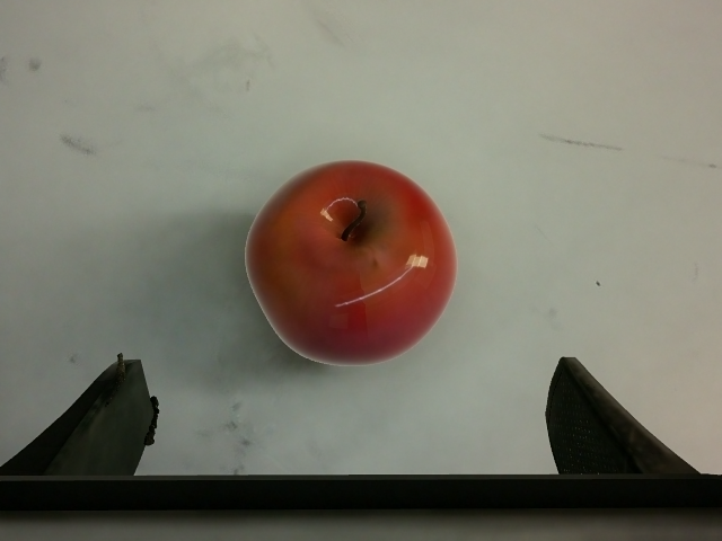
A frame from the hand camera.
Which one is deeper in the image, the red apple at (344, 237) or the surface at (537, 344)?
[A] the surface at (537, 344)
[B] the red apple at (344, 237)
A
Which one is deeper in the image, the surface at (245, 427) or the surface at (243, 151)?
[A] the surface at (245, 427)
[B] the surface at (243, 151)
B
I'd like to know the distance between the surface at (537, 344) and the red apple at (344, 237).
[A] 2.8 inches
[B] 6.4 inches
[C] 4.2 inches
C
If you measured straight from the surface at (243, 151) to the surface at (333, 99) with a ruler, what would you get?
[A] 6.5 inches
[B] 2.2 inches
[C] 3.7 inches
B
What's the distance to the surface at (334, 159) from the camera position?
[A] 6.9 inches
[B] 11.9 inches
B
